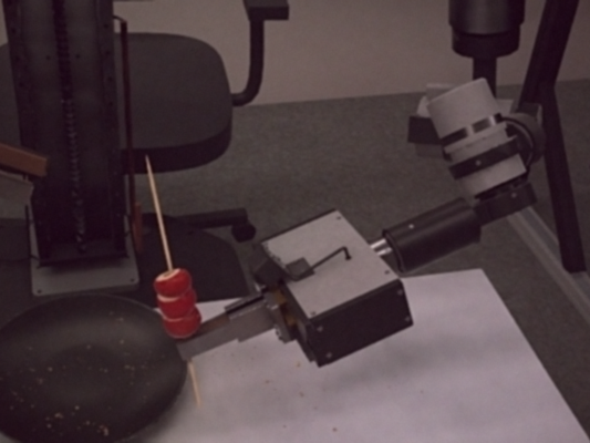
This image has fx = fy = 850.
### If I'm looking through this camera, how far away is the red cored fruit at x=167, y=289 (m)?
Approximately 0.7m.

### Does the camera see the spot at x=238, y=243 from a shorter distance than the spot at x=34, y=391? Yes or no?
No.

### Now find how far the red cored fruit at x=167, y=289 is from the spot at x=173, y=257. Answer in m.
roughly 0.8m

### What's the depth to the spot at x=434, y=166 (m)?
Roughly 2.4m from the viewpoint.

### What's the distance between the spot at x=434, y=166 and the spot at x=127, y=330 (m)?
roughly 1.6m

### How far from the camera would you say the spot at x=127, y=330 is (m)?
Roughly 0.9m.

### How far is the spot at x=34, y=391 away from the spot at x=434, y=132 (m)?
About 0.5m apart.

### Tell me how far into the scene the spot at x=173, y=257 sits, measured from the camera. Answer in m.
Depth: 1.5m.

